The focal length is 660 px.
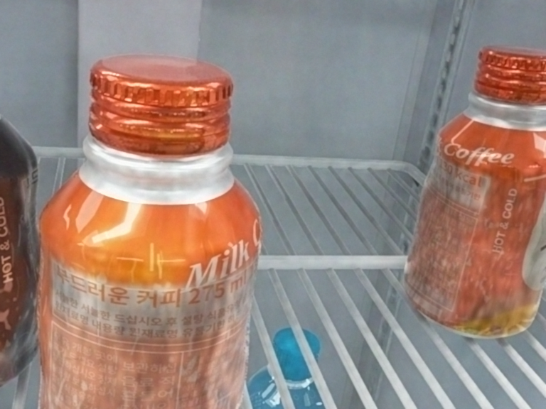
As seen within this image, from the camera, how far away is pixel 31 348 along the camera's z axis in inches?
9.70

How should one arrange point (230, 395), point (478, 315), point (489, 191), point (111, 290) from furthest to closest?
point (478, 315), point (489, 191), point (230, 395), point (111, 290)

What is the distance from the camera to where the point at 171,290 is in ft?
0.546

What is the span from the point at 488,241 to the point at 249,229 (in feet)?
0.479

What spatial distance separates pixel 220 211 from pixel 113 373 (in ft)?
0.171

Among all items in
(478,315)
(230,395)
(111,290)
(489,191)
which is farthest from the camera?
(478,315)

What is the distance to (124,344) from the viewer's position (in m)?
0.172

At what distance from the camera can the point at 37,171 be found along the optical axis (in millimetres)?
227

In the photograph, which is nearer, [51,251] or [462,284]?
[51,251]

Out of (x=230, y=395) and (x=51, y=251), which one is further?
(x=230, y=395)

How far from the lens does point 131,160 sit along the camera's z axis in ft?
0.542

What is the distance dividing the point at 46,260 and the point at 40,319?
0.068 ft

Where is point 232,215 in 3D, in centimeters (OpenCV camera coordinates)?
(-1.1, 0.3, 17.8)

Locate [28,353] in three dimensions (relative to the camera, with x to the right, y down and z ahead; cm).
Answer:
(-9.1, 5.6, 24.5)

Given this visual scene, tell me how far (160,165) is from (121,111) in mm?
16

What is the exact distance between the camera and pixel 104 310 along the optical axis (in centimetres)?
16.9

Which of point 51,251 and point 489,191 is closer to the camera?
point 51,251

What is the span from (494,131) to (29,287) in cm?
19.8

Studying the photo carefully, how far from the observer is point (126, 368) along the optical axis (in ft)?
0.576

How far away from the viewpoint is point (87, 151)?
0.565ft

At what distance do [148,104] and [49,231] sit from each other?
0.145ft

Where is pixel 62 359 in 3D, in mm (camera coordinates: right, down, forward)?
(-58, 43, 181)

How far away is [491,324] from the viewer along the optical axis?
30.2 centimetres
